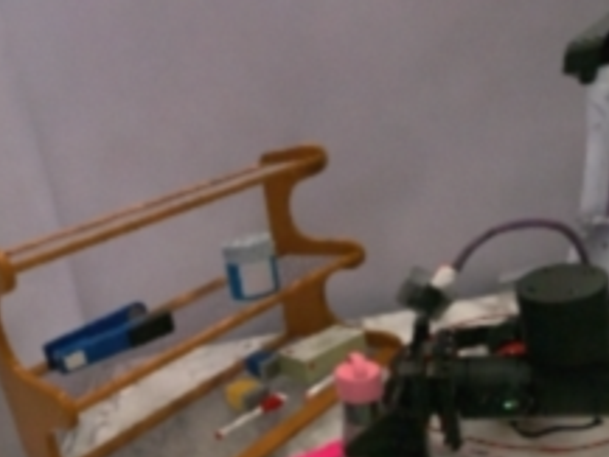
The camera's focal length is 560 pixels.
Distance from camera: which is greater, the spot at pixel 481,253 or the spot at pixel 209,65?
The spot at pixel 481,253
Range to the spot at pixel 284,71 in centimeters? Round it. Don't use digits.
Ninety-six centimetres
Report the point-to-point distance between the spot at pixel 82,144 and the spot at pixel 481,253. (in centimeters) Round it. Don't use digits.
Seventy centimetres
